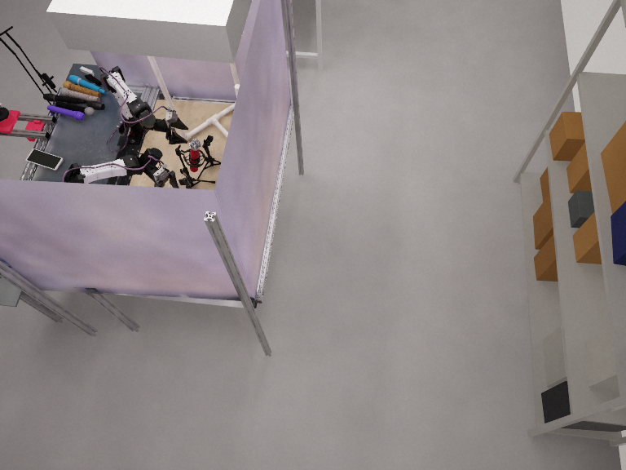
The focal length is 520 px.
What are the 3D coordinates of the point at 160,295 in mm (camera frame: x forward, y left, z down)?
(2428, 714, 284)

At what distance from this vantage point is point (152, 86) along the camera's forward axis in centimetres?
293.1

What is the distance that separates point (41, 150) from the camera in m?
2.773

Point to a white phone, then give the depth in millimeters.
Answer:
[50,160], 2728 millimeters

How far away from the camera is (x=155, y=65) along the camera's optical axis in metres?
2.274

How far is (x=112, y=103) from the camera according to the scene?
290.4 centimetres

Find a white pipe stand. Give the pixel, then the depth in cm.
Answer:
(215, 117), 280.1 cm

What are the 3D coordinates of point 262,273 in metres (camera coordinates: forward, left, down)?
(2.440, 0.235, 0.182)

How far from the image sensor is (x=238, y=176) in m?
1.821

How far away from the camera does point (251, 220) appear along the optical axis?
212.0 centimetres

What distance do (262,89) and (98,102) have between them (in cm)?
124.8

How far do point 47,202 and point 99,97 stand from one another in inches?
56.65

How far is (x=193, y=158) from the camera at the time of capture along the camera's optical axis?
2.358 m

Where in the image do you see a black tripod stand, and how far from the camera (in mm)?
(184, 169), 2499 mm

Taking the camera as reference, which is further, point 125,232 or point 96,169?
point 96,169

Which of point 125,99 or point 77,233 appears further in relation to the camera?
point 125,99

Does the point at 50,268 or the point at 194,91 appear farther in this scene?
the point at 194,91

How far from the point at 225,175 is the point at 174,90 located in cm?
153.1

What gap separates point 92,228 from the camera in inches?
72.35

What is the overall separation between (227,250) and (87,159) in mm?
1425
